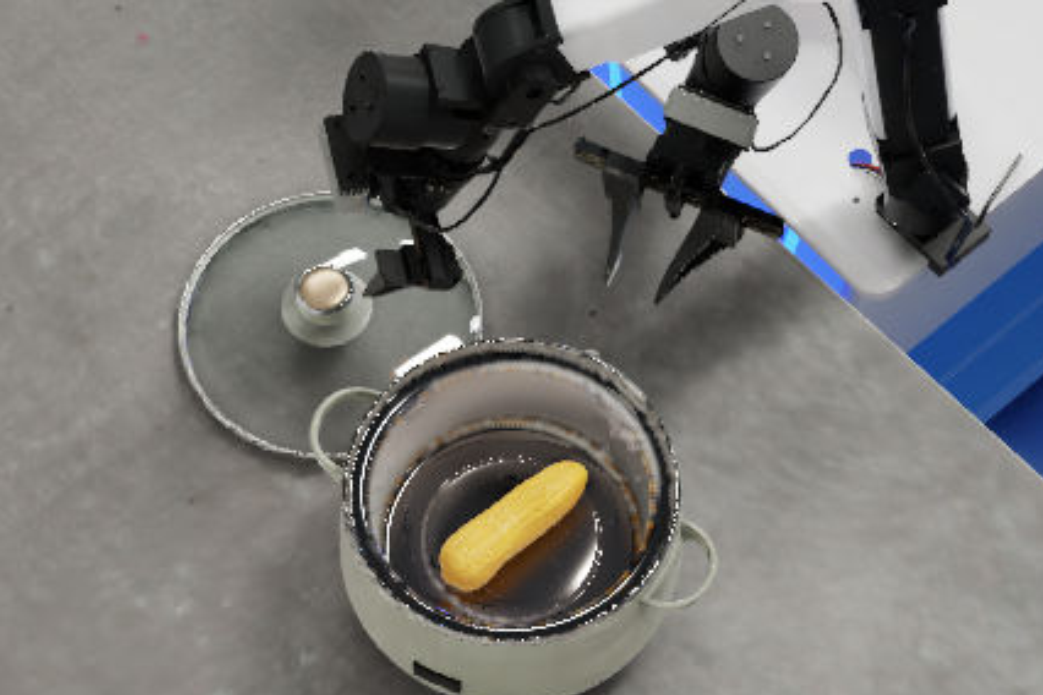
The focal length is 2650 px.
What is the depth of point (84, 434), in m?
2.02
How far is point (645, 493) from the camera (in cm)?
189.9
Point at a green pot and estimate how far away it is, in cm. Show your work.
Pixel: (576, 598)
Opposite edges: (447, 350), (577, 692)
Apparent span = √((577 - 447)² + (692 - 350)²) = 366 px
Physical span ≈ 26.3 cm
Distance = focal length × physical span / apparent span = 2650 × 26.3 / 366 = 190.4 cm
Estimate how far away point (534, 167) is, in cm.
212.0
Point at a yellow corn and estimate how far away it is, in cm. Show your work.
Pixel: (495, 544)
Opposite edges: (444, 579), (580, 463)
Apparent span = √((580 - 444)² + (579 - 463)²) = 179 px
Physical span ≈ 13.3 cm
Distance = focal length × physical span / apparent span = 2650 × 13.3 / 179 = 196.9 cm
